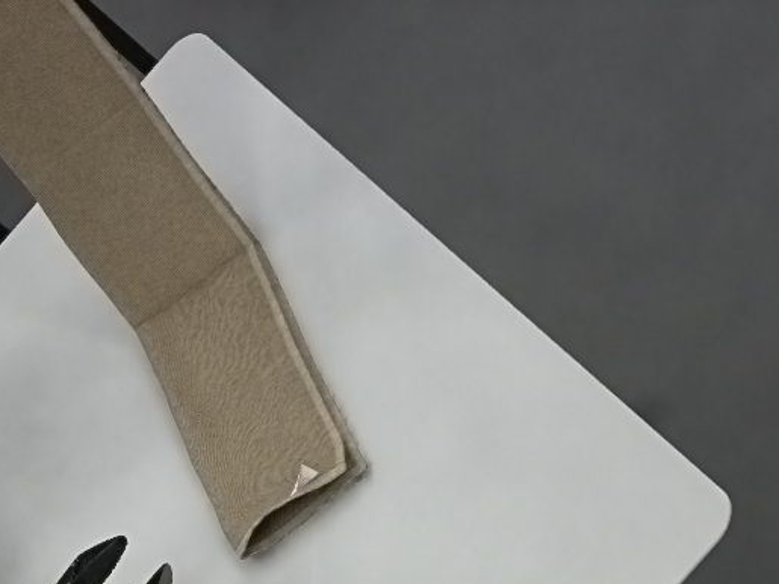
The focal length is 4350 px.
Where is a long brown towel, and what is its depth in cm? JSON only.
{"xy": [112, 179], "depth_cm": 457.6}
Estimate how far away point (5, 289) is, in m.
4.826
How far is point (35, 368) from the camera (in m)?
4.720
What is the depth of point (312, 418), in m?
4.371
